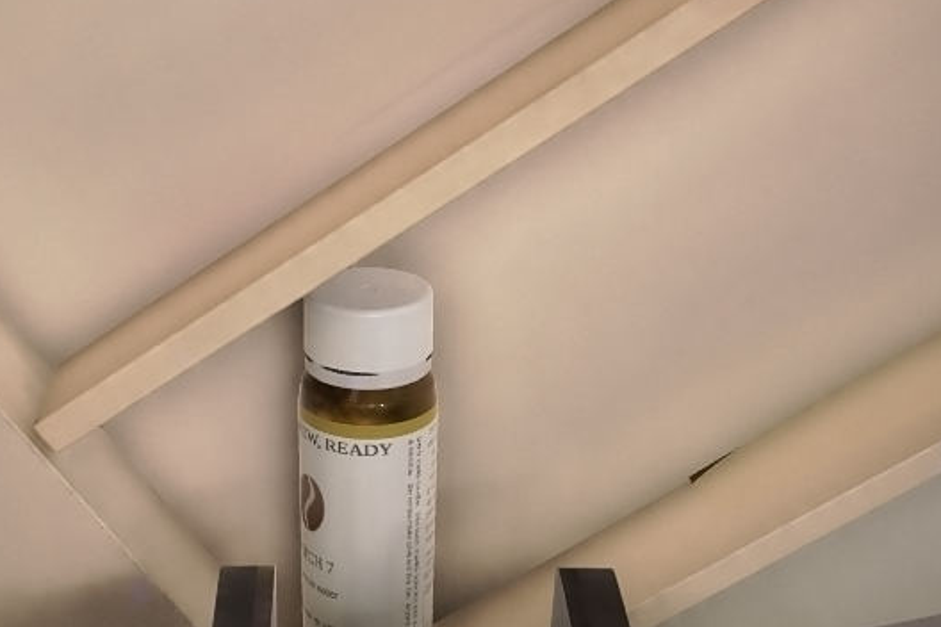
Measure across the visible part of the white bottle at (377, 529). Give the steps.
Real span ≈ 2.3 cm
Opposite edges: (301, 529), (434, 529)
Apparent span = 434 - 301 = 133 px
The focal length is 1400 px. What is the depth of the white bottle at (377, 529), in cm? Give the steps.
Depth = focal length * real span / apparent span = 1400 * 2.3 / 133 = 24.2 cm
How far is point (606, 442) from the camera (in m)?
0.26
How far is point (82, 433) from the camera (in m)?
0.23
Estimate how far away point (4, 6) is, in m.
0.22
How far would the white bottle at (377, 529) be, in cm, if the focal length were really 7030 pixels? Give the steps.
Depth = focal length * real span / apparent span = 7030 * 2.3 / 133 = 121.6 cm
